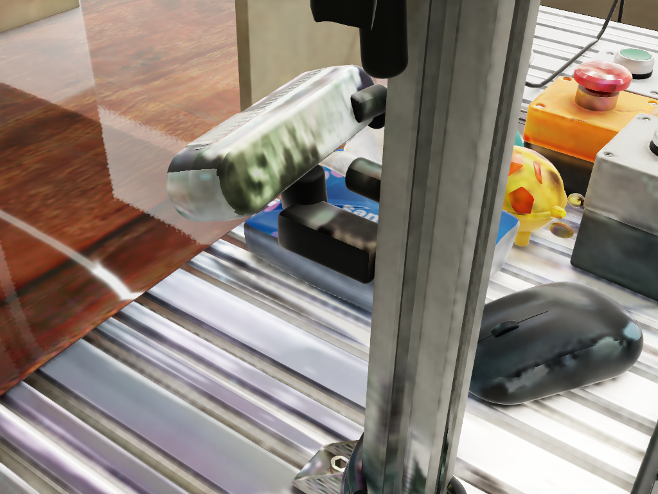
Input: Please compute the straight-line distance between point (426, 487) and the black computer mouse at (579, 334). (in inches)
Output: 5.7 inches.
Input: Give me the depth of the black computer mouse at (579, 334). (in inches)
Output: 15.3 inches.
Input: the depth at point (207, 410)? (in inches)
Output: 15.8 inches.
Input: Can you tell how far point (337, 417) is from the camera? (in inches)
Output: 15.2 inches.
Input: Checking: how far is point (103, 327) from my camera right now? (in inches)
Output: 17.1 inches.
Input: Work out how far point (236, 267) is from the camera's viewpoint. (in inches)
Output: 19.0 inches.
Input: Is point (494, 76) farther from the camera than point (266, 389), or is it the other way around?
Output: Point (266, 389).
